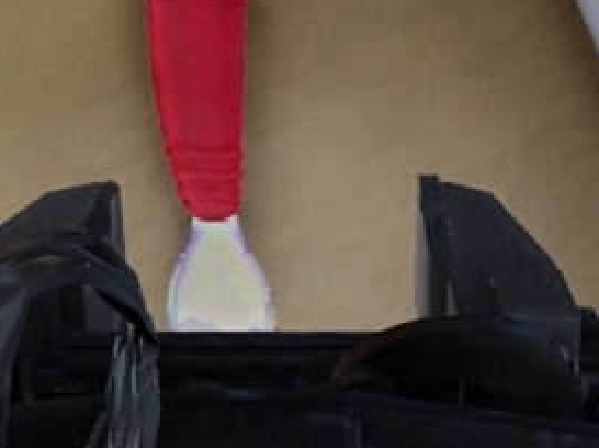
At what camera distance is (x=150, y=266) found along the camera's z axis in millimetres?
250

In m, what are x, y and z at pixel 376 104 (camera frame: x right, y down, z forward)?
(0.017, -0.026, 0.231)

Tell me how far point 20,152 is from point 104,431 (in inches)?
5.35

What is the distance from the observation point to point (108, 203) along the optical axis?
168mm

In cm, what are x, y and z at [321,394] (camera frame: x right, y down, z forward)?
(0.2, 1.9, 11.9)

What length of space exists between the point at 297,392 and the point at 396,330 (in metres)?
0.01

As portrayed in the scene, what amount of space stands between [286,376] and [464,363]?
2.4 centimetres

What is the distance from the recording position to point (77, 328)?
14.8cm

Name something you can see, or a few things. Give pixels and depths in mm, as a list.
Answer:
- red handled fork [196,5]: 210 mm

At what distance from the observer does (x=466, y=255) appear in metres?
0.15

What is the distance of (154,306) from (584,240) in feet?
0.33

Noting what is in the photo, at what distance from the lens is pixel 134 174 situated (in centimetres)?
23.9

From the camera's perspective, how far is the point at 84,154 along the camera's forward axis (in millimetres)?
237

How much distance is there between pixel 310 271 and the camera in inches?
9.81

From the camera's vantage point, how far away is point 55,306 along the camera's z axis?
0.474 feet
